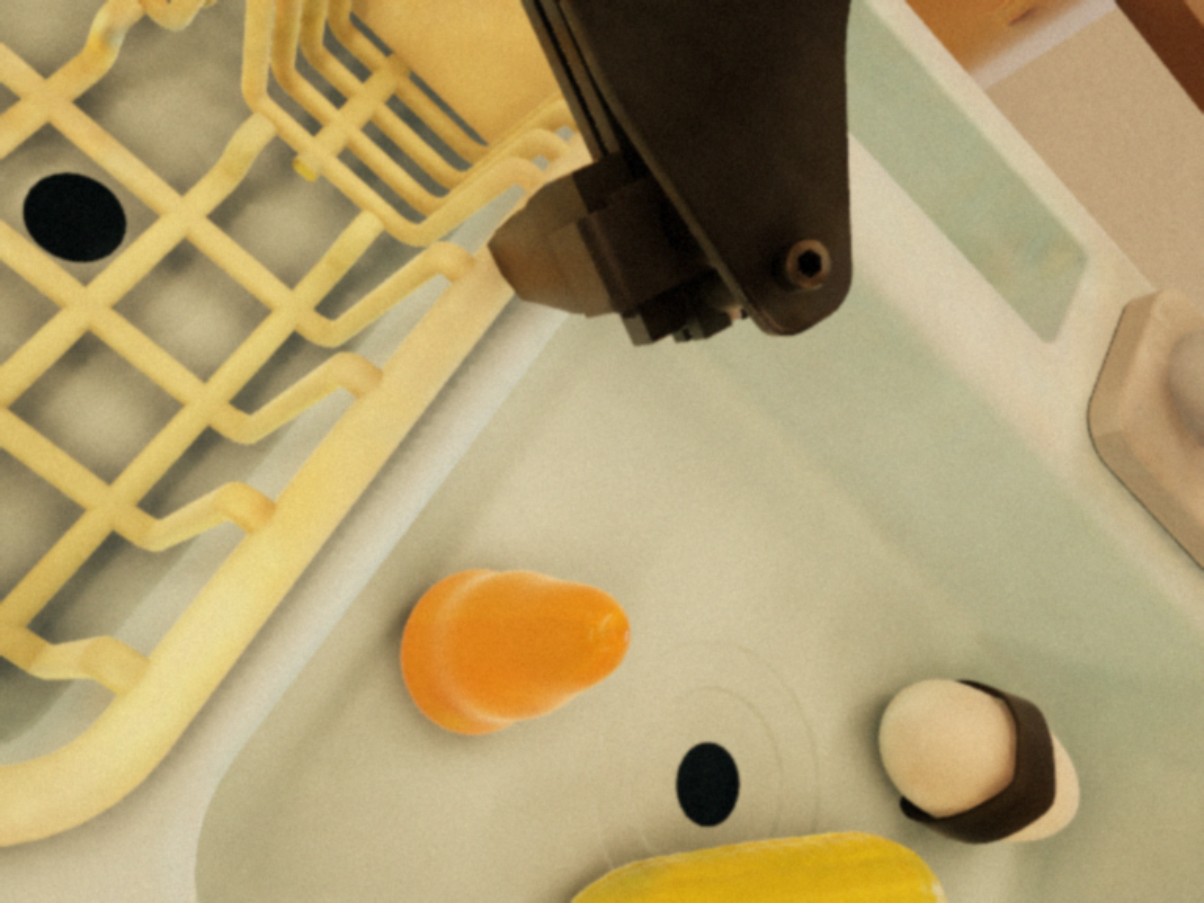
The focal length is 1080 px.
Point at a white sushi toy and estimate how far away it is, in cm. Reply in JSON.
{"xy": [957, 789], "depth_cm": 24.4}
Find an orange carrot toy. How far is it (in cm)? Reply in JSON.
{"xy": [499, 623], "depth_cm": 18.3}
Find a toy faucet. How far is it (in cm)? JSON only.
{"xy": [1131, 417], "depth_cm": 23.7}
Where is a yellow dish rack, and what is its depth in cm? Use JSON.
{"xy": [483, 38], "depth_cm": 20.0}
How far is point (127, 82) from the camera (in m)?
0.204
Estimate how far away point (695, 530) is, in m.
0.253
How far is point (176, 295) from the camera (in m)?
0.200
